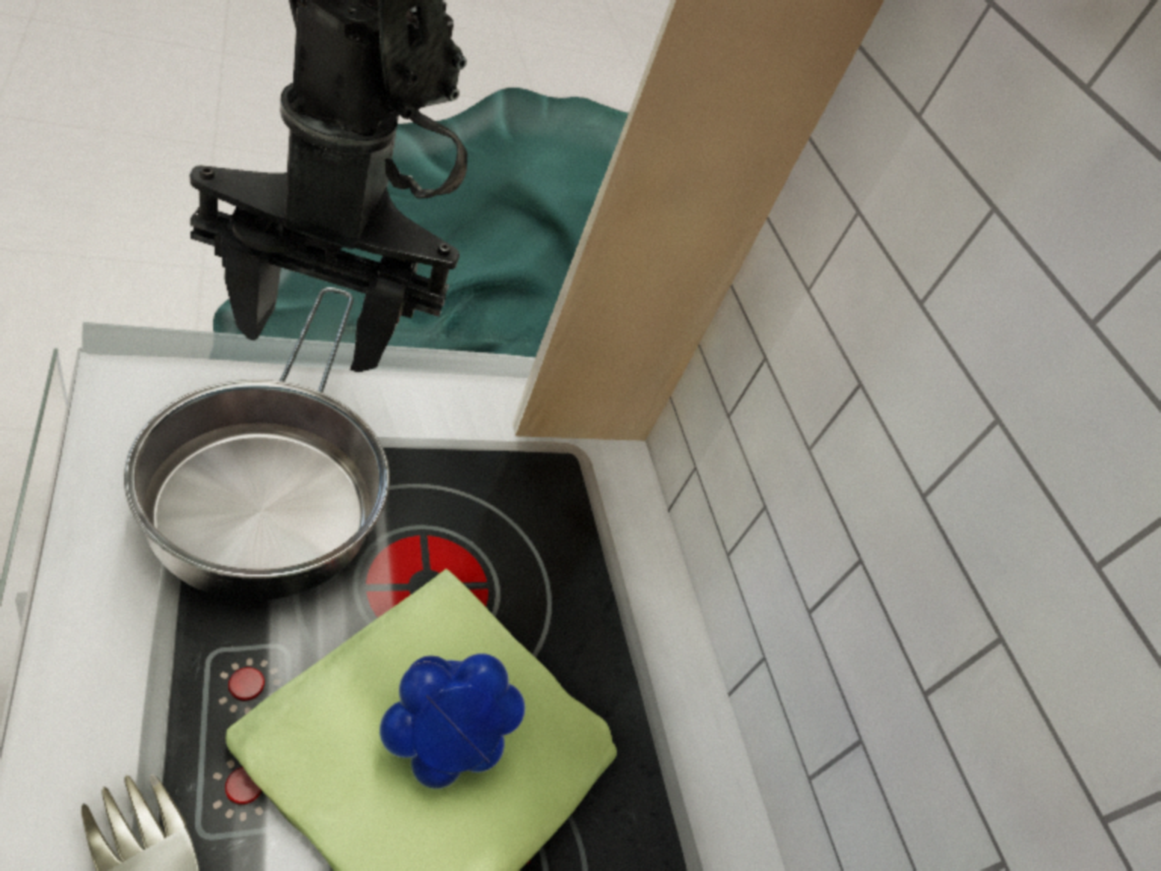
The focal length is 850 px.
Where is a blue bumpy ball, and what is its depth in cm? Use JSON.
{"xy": [470, 711], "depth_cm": 28.5}
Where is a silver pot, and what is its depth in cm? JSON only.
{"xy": [278, 520], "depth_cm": 35.5}
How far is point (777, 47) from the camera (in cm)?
29.8
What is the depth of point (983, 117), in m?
0.25
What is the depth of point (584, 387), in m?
0.41
